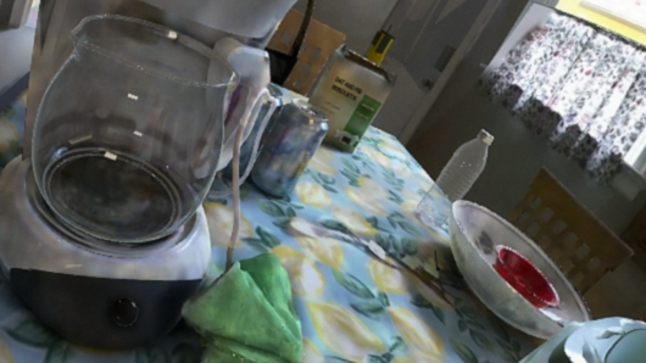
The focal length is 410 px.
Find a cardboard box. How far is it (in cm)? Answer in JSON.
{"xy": [350, 117], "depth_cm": 81.8}
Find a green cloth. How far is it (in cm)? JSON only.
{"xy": [224, 312], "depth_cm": 27.1}
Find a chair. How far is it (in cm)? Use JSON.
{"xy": [566, 202], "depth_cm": 112.0}
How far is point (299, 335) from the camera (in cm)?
31.8
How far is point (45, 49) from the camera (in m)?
0.23
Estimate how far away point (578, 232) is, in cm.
105.7
